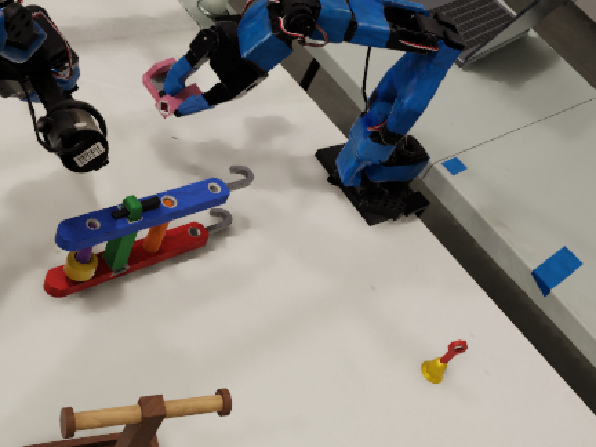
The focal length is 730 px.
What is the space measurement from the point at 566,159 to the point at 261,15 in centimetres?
71.2

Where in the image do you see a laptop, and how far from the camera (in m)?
[484,35], 1.348 m

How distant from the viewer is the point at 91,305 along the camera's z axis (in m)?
0.679

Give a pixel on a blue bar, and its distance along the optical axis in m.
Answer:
(196,200), 0.694 m

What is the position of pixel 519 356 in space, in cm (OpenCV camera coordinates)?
(26.5, 16.0, 85.5)

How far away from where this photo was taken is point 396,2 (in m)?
0.745

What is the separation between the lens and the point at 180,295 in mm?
723

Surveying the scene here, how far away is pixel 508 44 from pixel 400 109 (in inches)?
28.50

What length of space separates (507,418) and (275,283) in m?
0.295

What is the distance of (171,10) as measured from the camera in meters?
1.022

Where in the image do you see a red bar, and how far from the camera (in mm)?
(173, 246), 740 mm

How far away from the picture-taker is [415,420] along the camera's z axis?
28.97 inches

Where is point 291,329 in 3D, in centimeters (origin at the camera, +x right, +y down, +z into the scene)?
(-0.6, 10.8, 75.0)

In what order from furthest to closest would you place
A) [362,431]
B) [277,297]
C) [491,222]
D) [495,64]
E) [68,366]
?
[495,64]
[491,222]
[277,297]
[362,431]
[68,366]

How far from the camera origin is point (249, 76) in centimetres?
71.4

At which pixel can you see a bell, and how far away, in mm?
(436,377), 773 mm

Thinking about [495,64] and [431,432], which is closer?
[431,432]

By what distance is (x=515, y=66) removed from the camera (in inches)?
53.26

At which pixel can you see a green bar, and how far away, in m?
(112, 253), 0.684 m

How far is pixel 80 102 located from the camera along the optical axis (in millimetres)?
552

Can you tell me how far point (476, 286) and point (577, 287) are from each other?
0.604 feet

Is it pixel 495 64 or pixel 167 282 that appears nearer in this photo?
pixel 167 282
